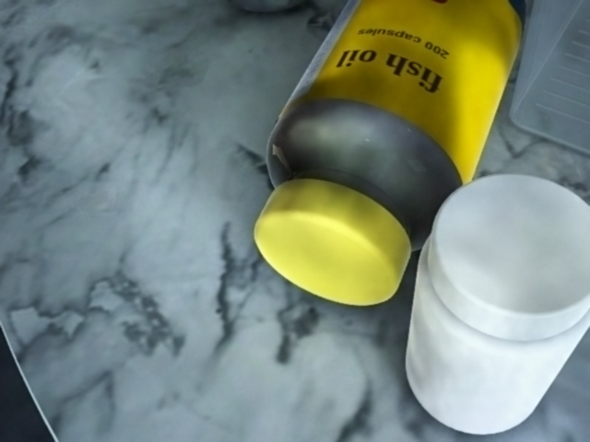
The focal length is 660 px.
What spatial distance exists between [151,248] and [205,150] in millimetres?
60

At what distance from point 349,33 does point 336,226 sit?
0.279 feet

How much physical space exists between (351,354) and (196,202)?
0.344ft

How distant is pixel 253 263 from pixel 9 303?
10.8 cm

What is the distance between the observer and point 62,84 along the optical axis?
0.363m

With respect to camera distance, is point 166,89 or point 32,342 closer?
point 32,342

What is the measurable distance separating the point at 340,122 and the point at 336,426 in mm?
112

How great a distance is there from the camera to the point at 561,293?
0.538 ft

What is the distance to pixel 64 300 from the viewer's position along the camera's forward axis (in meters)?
0.285

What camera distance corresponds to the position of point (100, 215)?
309 mm

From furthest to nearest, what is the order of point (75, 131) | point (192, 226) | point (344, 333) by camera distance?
point (75, 131) → point (192, 226) → point (344, 333)

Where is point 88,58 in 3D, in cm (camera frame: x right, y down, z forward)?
(-11.8, -9.3, 37.4)

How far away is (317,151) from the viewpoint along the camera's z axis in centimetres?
23.1

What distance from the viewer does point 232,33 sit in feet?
1.232

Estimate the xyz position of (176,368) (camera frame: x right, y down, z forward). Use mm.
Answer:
(-47, 59, 262)

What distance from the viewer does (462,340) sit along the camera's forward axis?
18.0 centimetres

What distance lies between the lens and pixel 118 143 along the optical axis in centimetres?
33.5

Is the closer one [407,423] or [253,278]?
[407,423]

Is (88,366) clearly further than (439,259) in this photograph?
Yes

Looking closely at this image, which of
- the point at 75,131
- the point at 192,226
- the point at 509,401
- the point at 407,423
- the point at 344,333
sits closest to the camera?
the point at 509,401

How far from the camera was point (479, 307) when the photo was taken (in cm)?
16.6

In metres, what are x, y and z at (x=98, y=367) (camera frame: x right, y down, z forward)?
(-0.080, 0.060, 0.265)

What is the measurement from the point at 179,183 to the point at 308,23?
0.128 meters
